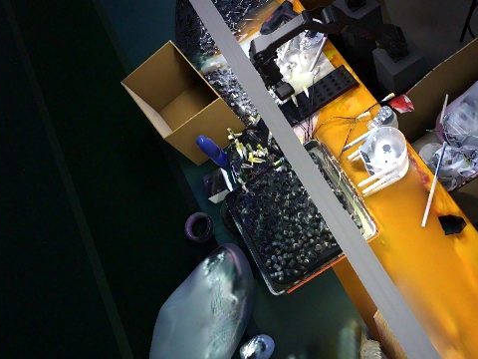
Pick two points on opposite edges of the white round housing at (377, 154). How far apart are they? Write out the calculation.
Physical size ≈ 15.1 cm
Edges: (365, 132), (387, 172)
Size in pixels = √((387 − 365)² + (172 − 132)²) = 46 px
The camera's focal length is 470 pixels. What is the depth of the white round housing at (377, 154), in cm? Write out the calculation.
Distance from the camera = focal length × physical size ÷ size in pixels = 470 × 15.1 ÷ 46 = 154.3 cm
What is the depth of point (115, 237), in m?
1.794
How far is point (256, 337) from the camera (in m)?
1.501
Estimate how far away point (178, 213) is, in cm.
175.5
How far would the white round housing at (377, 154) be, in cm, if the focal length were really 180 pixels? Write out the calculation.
Distance from the camera = focal length × physical size ÷ size in pixels = 180 × 15.1 ÷ 46 = 59.1 cm
